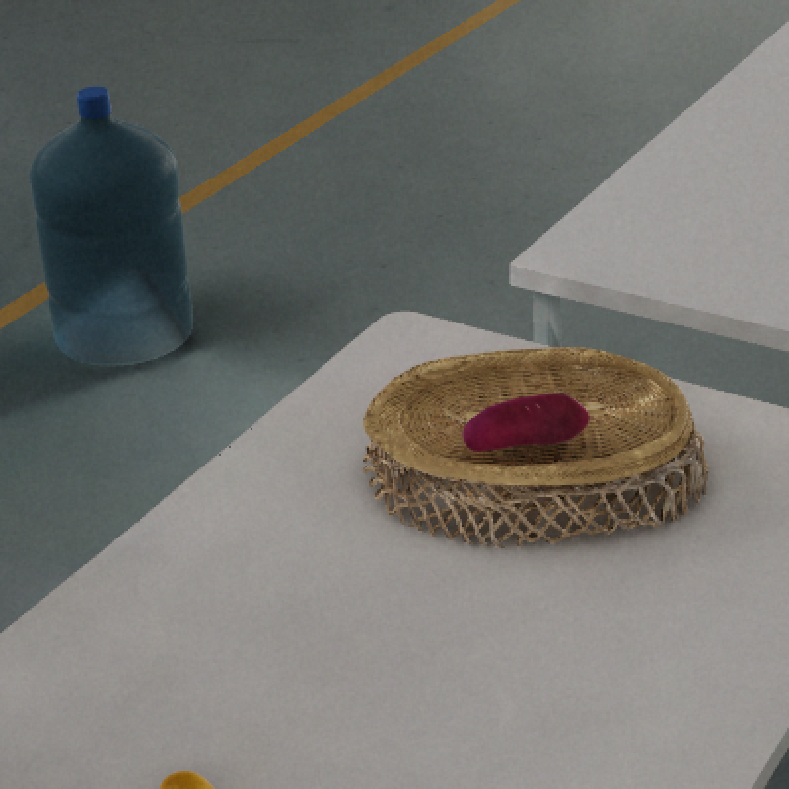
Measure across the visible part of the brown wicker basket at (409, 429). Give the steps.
Physical size: about 30.5 cm
Opposite edges: (362, 460), (700, 433)
Apparent size = sqrt((700 - 362)^2 + (460 - 433)^2) = 339 px
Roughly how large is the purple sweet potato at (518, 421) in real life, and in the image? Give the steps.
Physical size: about 11.0 cm
Opposite edges: (463, 428), (589, 414)
Apparent size = sqrt((589 - 463)^2 + (428 - 414)^2) = 127 px
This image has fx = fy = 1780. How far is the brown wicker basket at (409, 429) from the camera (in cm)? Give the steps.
Depth = focal length * physical size / apparent size = 1780 * 30.5 / 339 = 160.1 cm
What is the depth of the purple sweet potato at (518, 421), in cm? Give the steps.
Depth = focal length * physical size / apparent size = 1780 * 11.0 / 127 = 154.2 cm
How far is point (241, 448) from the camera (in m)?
1.695
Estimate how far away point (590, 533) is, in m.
1.542
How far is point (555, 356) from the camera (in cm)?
168.8
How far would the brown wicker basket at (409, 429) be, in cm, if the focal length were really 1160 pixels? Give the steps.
Depth = focal length * physical size / apparent size = 1160 * 30.5 / 339 = 104.4 cm
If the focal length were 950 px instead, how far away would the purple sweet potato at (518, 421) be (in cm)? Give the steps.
Depth = focal length * physical size / apparent size = 950 * 11.0 / 127 = 82.3 cm
